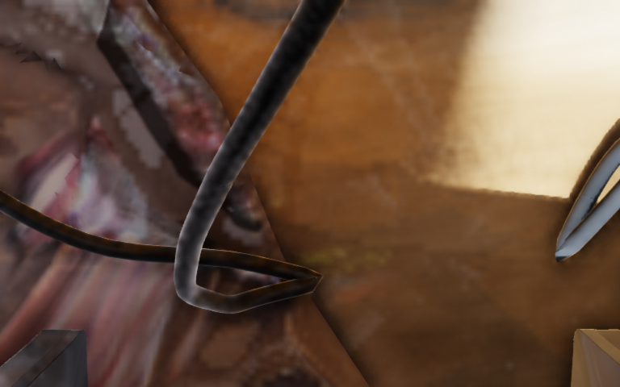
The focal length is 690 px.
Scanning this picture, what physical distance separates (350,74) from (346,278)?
0.133 feet

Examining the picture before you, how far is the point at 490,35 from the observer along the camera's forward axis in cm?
13.0

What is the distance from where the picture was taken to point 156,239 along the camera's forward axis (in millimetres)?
139

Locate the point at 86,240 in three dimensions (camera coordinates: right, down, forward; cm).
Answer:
(-4.1, 0.9, 12.7)

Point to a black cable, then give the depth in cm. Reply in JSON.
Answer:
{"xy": [283, 64], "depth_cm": 6.1}

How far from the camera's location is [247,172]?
13.8 centimetres

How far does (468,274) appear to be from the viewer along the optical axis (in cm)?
13.6

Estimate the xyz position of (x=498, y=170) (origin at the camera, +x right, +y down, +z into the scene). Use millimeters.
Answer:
(36, -4, 133)

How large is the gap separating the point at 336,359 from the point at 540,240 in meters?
0.045

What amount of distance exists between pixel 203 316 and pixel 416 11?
70 mm

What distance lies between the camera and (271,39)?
0.136 meters

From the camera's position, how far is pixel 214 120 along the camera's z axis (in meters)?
0.136

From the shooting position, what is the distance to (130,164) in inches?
5.45

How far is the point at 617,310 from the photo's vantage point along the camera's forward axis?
0.132 m
